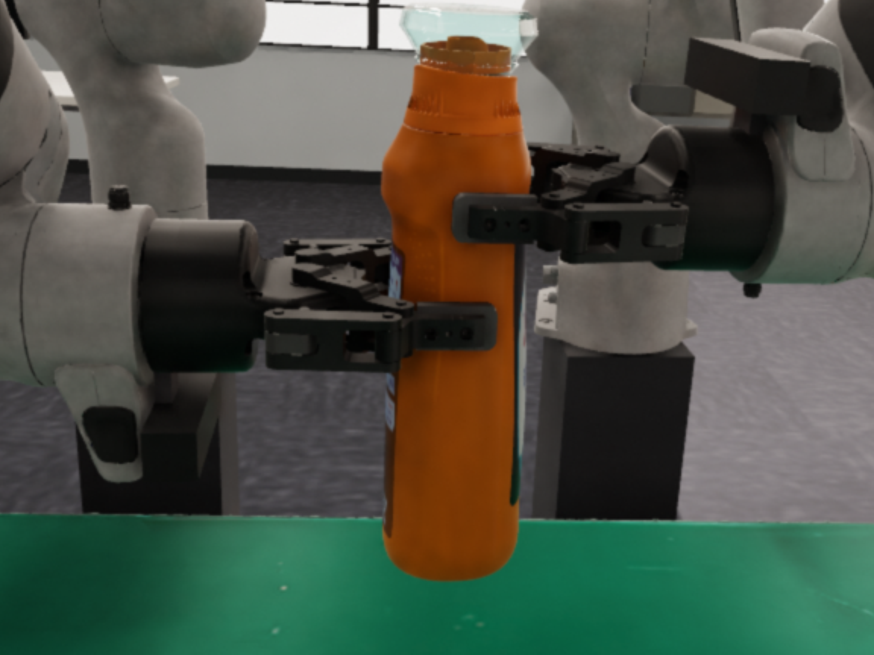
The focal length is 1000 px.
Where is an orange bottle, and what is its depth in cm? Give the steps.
Pixel: (452, 478)
Opposite edges: (446, 581), (458, 73)
Size in pixels = sqrt((458 - 446)**2 + (581 - 73)**2) = 508 px
Real size ~ 25.7 cm
Distance from the camera = focal length * real size / size in pixels = 1000 * 25.7 / 508 = 50.6 cm
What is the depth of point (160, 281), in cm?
45.5
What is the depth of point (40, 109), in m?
0.478
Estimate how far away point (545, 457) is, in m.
1.186
